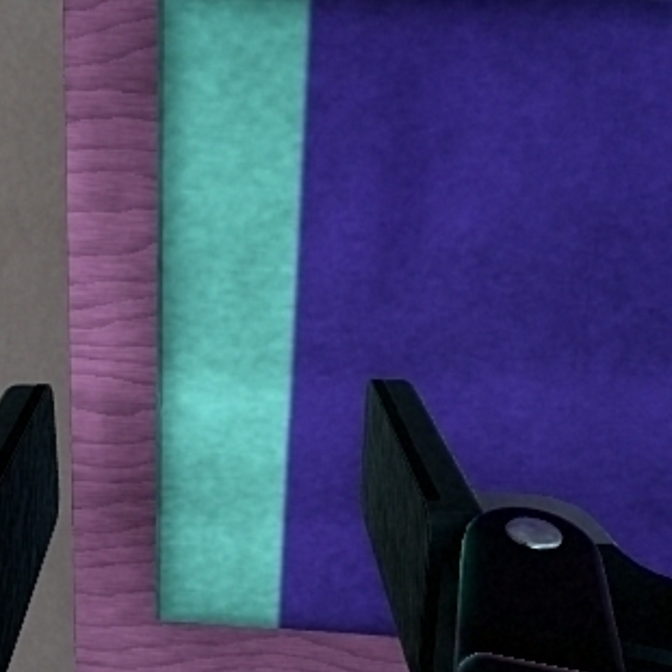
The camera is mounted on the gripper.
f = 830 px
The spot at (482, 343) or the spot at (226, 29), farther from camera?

the spot at (482, 343)

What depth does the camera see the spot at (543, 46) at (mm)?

~140 mm

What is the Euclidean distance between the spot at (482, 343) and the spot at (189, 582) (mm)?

~73 mm

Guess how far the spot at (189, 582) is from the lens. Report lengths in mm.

~165 mm

